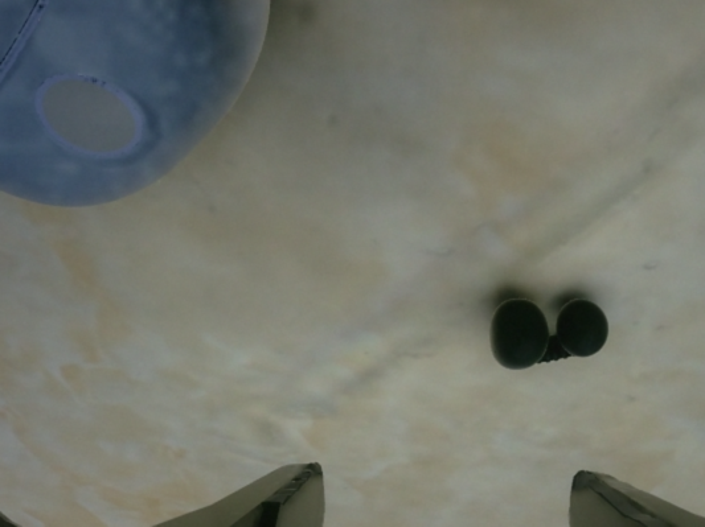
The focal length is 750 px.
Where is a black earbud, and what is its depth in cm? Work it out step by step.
Location: (511, 345)
Edges: (489, 334), (608, 334)
Span in pixels = 608 - 489 = 119 px
True span ~ 2.7 cm
Distance from the camera = focal length * true span / span in pixels = 750 * 2.7 / 119 = 17.0 cm
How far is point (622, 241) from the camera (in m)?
0.162
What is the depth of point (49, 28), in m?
0.098
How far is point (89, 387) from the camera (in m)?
0.213
